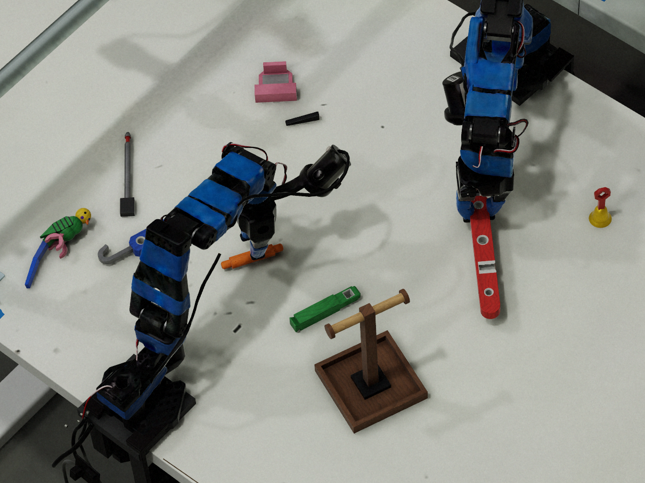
how far the red bar located at (491, 288) from the green bar located at (305, 318)
(a) 0.23 m
(b) 0.13 m
(c) 0.07 m
a

From the toy bird located at (61, 236), how far is the blue bar located at (136, 250)?
(a) 0.01 m
(b) 0.05 m
(c) 0.02 m
(d) 0.09 m
d

How far would I have to move to get from the pin located at (130, 205) to the perch located at (380, 374) in a straight line?
(a) 0.41 m
(b) 0.65 m
(c) 1.04 m
a

